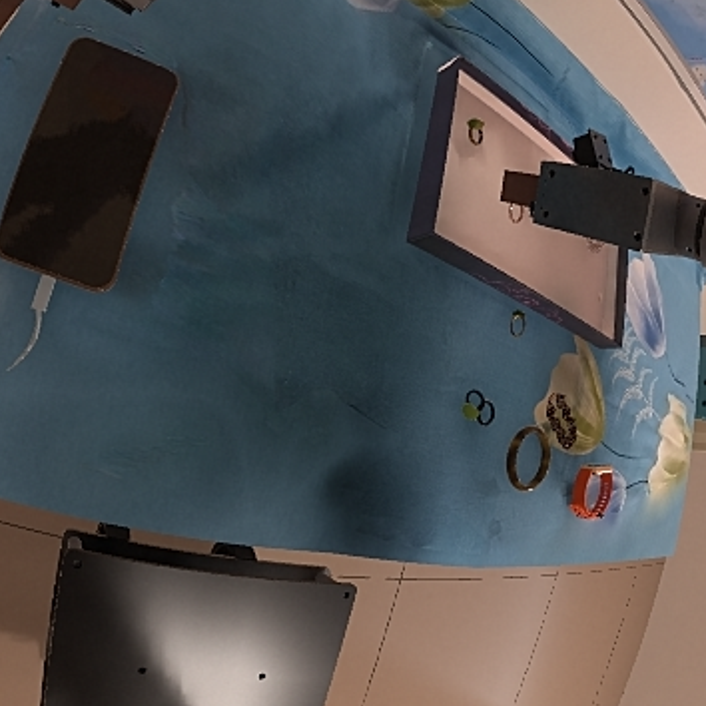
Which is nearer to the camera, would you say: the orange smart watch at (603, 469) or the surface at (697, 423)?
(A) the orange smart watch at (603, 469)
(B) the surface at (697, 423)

A

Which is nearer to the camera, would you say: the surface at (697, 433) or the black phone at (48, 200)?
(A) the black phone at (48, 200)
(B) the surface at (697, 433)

A

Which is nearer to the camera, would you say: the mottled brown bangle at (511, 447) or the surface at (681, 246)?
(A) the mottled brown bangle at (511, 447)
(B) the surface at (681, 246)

B

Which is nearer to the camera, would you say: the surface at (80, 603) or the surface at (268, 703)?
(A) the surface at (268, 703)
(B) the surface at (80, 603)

B

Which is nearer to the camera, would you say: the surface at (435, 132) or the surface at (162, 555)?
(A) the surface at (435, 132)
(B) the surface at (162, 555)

A

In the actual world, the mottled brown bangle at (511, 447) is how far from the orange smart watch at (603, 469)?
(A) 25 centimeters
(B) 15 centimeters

B

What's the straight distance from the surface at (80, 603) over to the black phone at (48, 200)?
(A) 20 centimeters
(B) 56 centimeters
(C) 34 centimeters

B

